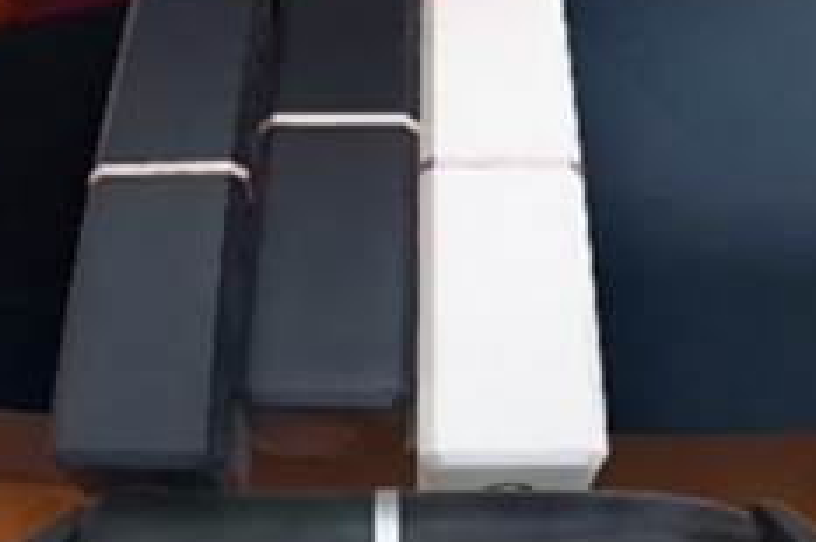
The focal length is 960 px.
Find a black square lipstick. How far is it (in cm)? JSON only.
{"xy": [330, 57], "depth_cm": 12.7}
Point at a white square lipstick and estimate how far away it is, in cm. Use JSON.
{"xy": [485, 253], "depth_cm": 11.1}
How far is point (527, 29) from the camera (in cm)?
13.1
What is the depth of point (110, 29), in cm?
15.6
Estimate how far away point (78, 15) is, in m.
0.158
